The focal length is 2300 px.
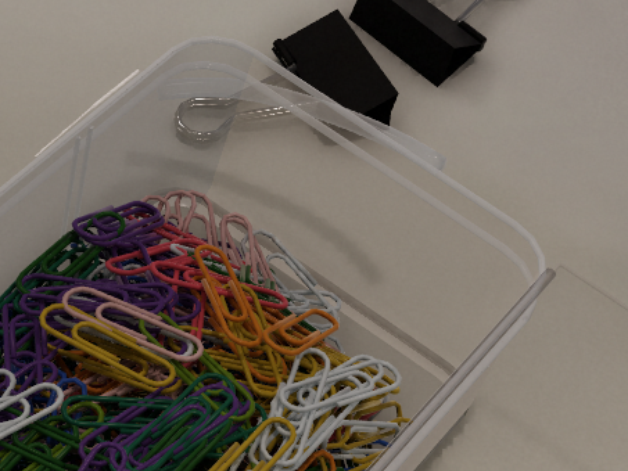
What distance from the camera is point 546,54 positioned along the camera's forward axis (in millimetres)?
564

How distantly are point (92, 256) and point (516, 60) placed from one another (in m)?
0.144

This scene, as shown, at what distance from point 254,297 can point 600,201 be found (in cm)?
11.0

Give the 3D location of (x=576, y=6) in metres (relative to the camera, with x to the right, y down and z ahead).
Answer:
(0.066, -0.058, 0.578)

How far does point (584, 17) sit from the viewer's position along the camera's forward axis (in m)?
0.576

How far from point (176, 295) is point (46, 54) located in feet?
0.307

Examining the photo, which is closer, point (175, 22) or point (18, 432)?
point (18, 432)

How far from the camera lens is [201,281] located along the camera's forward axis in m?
0.454

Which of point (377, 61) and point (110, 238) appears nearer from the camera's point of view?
point (110, 238)

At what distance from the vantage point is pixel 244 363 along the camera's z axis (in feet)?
1.461

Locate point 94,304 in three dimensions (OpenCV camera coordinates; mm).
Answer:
(-43, 13, 448)

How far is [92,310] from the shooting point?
0.447 metres

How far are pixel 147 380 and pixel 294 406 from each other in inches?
1.13

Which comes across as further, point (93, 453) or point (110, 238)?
point (110, 238)

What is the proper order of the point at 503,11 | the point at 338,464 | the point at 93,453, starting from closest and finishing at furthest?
the point at 93,453 → the point at 338,464 → the point at 503,11

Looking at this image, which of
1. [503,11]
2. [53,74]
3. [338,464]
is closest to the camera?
[338,464]

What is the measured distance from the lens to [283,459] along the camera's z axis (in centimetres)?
43.3

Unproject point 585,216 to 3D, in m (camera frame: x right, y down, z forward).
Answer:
(0.062, -0.004, 0.530)

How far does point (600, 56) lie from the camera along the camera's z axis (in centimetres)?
56.8

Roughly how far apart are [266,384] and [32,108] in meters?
0.099

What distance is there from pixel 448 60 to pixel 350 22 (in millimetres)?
29

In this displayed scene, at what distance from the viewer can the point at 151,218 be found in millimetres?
480

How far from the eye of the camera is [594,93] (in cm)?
55.8
